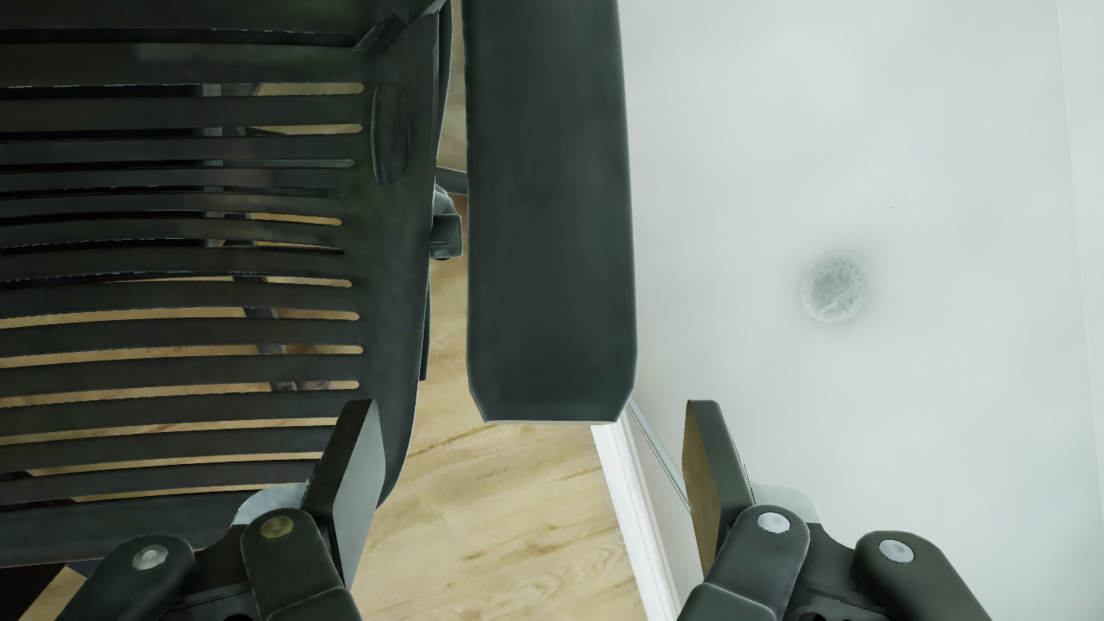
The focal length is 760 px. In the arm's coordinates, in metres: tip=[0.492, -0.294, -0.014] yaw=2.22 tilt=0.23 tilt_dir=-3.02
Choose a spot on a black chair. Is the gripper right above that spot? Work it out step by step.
Black chair: pixel (548, 339)
Spot straight below the gripper: (524, 376)
Error right in the image ≈ 0.008 m
Error up in the image ≈ 0.009 m
Image right, in the arm's axes = (cos(yaw), sin(yaw)) = (cos(2.22), sin(2.22)) = (-0.605, 0.797)
Image up, in the arm's axes = (-sin(yaw), cos(yaw)) = (-0.797, -0.605)
Move = error right × image right + error up × image up = 0.008 × (-0.605, 0.797) + 0.009 × (-0.797, -0.605) = (-0.012, 0.001) m
Target = tip + move = (0.492, -0.294) + (-0.012, 0.001) = (0.480, -0.293) m
Length of the move = √((-0.012)² + 0.001²) = 0.012 m
Lined up (within 0.02 m)? 0.012 < 0.02, so yes
